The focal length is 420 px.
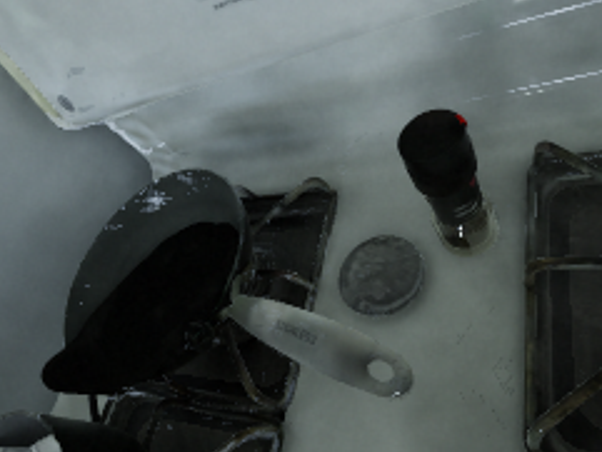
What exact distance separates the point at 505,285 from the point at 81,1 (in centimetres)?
40.0

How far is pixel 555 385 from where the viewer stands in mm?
242

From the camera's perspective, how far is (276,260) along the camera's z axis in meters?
0.432

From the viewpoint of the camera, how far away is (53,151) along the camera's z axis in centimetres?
52.7

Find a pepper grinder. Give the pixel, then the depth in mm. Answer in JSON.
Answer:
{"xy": [463, 221], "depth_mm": 276}

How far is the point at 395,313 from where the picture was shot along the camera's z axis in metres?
0.318

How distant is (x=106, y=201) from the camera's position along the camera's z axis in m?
0.572

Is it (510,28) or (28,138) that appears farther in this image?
(28,138)

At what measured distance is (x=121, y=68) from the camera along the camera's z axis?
40.6 centimetres

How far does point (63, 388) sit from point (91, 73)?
28.2 cm

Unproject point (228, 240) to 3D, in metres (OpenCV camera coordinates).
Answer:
(-0.058, 0.017, 0.378)

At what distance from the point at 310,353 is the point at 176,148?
1.352 ft

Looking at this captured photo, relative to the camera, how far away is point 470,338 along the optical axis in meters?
0.277

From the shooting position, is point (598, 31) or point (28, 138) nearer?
point (598, 31)

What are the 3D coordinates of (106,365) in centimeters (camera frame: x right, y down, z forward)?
(-14.6, 11.2, 33.2)

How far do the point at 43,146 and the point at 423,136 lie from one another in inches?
17.92

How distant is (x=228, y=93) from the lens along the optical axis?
0.457 m

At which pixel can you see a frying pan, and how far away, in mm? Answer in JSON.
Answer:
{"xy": [103, 273], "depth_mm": 446}
